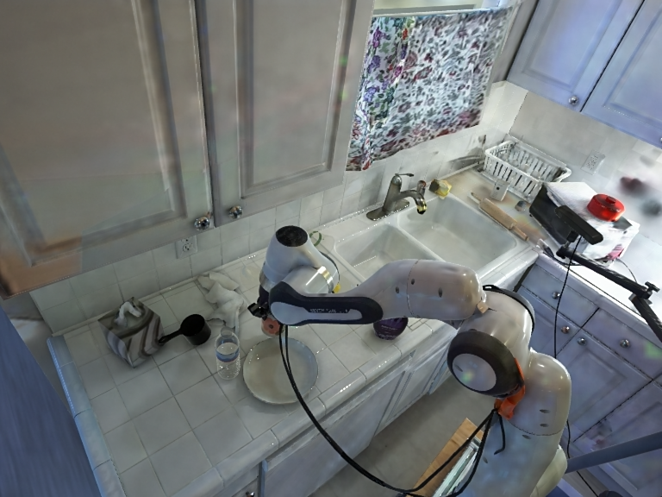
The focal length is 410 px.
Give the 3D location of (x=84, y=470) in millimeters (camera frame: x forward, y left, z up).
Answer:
(1738, 1059, -951)

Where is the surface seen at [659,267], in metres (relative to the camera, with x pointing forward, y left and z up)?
(1.822, -1.478, -0.087)

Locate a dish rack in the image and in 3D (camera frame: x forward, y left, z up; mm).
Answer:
(521, 177), at (2071, -975, 363)

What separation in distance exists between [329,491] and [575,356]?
1259mm

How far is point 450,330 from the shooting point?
157.2cm

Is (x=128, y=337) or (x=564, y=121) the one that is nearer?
(x=128, y=337)

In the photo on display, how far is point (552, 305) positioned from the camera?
6.024 feet

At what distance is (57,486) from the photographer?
1.684 meters

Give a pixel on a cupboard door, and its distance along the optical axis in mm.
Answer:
[583, 28], 1638 mm

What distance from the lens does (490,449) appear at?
0.754 m

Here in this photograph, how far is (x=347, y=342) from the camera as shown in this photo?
1305 mm

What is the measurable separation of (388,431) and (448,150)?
1439 millimetres

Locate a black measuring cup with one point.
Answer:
[196, 336]

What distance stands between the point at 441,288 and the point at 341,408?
696 millimetres

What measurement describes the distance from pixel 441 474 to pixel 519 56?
69.65 inches

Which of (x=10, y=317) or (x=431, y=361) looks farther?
(x=431, y=361)

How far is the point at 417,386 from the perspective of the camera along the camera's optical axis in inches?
71.99

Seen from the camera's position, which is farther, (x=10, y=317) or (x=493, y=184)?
(x=493, y=184)

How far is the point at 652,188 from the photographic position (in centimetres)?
190.2

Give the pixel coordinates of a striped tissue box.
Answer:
(129, 349)

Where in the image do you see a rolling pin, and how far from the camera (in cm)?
(512, 223), 183.1 cm

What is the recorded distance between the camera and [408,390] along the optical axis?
174.9 centimetres
